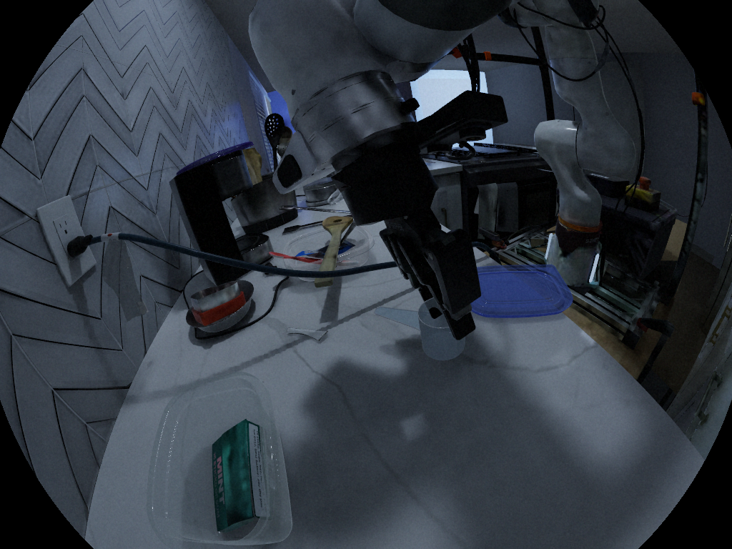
How far away from the viewer does the point at (x=392, y=495) sit, in millimetres? Leave out the unit. -> 154
What is the distance between the socket @ (x=72, y=227) and the blue plastic lid @ (x=522, y=302), measured point to point, in millimetres? Leave out the unit. -> 649
Could you estimate how far the frosted measuring scoop @ (x=442, y=340) is from the camera, in millimetres? Leave out the unit. -> 231
How distant is the heart shaped cookie cutter @ (x=204, y=312) from the power cable @ (x=114, y=235), in millimetres? Leave out the unit. -> 173
Let me know whether the blue plastic lid @ (x=522, y=302) is farther from the camera than 100 millimetres. Return a boolean. -> true
The heart shaped cookie cutter @ (x=204, y=312) and the power cable @ (x=114, y=235): which of them is farther from the lens? -> heart shaped cookie cutter
How far into the scene is the socket @ (x=72, y=227), counting from the camera, in millimetres? Leave out the unit. -> 215
